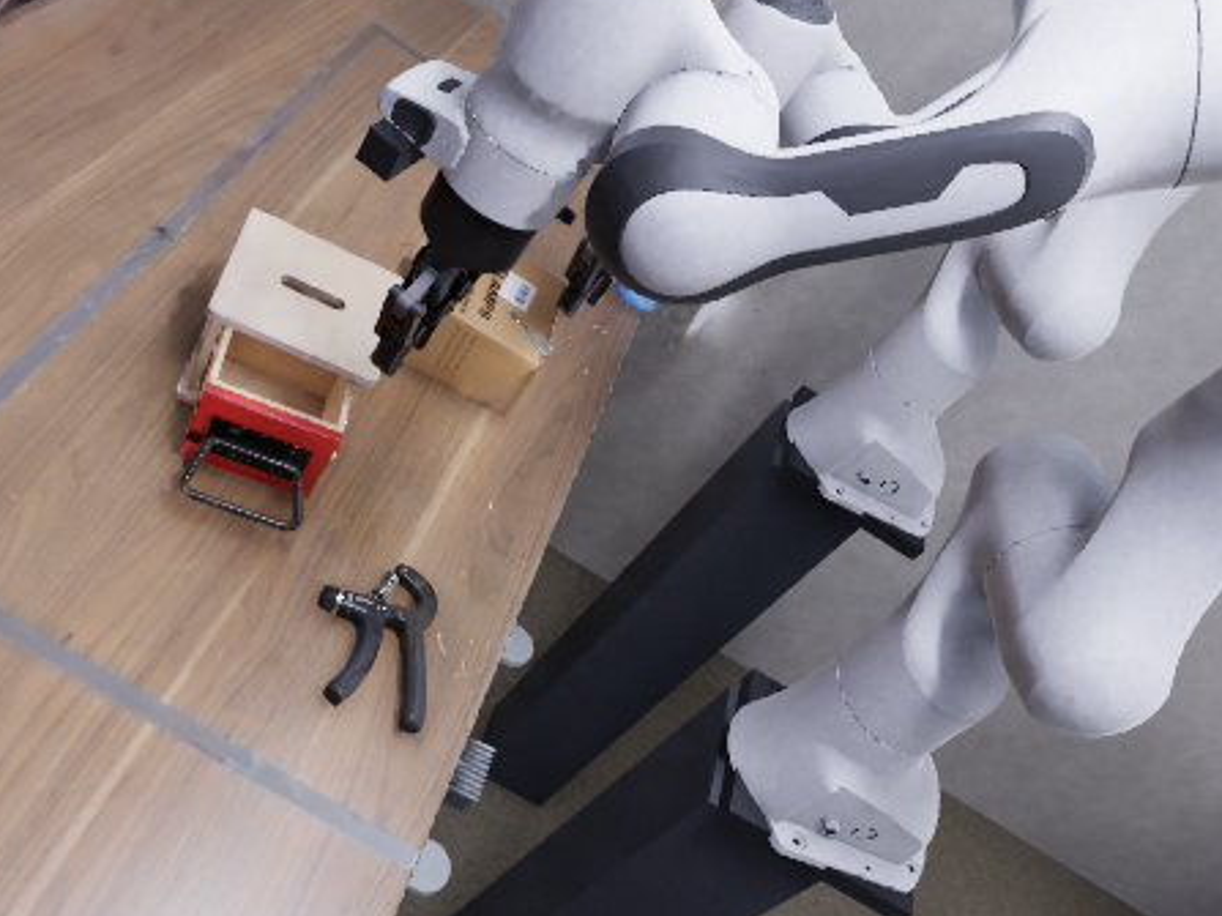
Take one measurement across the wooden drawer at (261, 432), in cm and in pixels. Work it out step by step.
Physical span ≈ 11.4 cm
Edge pixels: (197, 407), (330, 460)
Apparent span = √((330 − 197)² + (460 − 407)²) = 143 px
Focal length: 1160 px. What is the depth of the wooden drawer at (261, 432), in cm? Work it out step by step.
Distance from the camera = focal length × physical span / apparent span = 1160 × 11.4 / 143 = 92.5 cm
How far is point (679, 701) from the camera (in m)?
2.320
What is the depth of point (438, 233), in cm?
75.0
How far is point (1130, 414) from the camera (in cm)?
185.9
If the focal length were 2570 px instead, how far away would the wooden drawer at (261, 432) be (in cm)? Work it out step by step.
Distance from the camera = focal length × physical span / apparent span = 2570 × 11.4 / 143 = 204.9 cm
